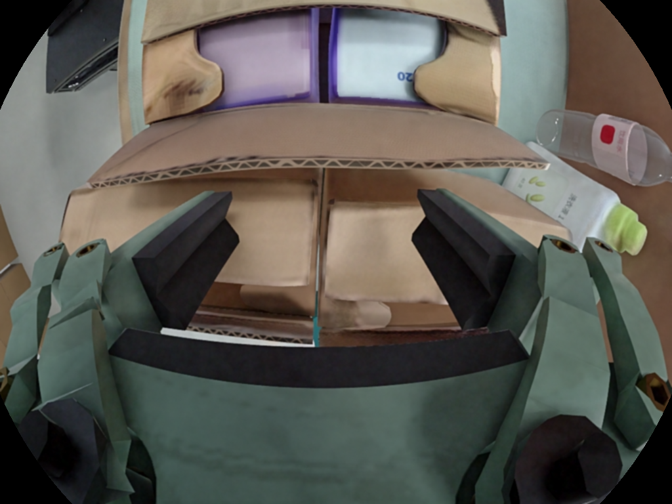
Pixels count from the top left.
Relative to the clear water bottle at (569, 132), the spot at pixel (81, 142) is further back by 44.1 cm.
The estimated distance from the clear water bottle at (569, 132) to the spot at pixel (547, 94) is 8.9 cm.
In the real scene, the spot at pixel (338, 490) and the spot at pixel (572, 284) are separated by 4.0 cm, point to point.
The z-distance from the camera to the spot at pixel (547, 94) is 20.6 cm.
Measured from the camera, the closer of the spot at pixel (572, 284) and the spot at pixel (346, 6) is the spot at pixel (572, 284).
